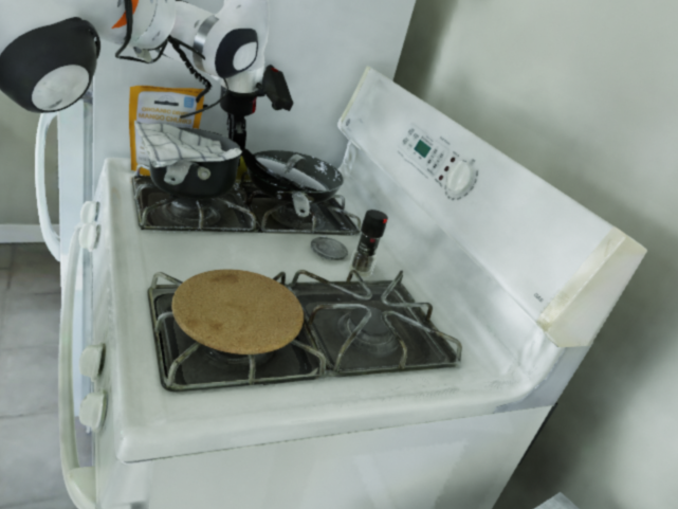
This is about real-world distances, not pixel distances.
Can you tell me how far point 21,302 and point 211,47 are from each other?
1584 mm

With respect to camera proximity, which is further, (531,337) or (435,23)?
(435,23)

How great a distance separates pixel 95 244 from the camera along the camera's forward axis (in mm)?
977

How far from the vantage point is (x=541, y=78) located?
1.059 m

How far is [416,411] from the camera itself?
2.325 ft

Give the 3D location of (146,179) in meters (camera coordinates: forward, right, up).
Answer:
(1.102, -0.400, 0.156)

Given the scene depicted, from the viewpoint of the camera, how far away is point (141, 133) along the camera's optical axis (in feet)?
3.104

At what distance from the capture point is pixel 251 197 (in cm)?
109.9

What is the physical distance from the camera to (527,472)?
108.8cm

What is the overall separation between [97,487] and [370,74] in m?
0.969

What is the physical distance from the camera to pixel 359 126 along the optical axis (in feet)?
3.959

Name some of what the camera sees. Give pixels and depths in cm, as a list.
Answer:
- black pan (223, 175): 98.7 cm
- checked towel (167, 137): 95.4 cm
- cork mat (214, 312): 70.8 cm
- grate (337, 364): 72.8 cm

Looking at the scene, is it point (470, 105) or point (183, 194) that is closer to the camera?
point (183, 194)

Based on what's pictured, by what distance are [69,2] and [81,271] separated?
2.717ft

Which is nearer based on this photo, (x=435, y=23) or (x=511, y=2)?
(x=511, y=2)

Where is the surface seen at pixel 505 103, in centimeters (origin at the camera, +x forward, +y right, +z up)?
(114.4, 34.4, 31.4)

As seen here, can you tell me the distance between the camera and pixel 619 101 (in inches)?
35.94

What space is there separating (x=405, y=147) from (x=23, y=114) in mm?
1740
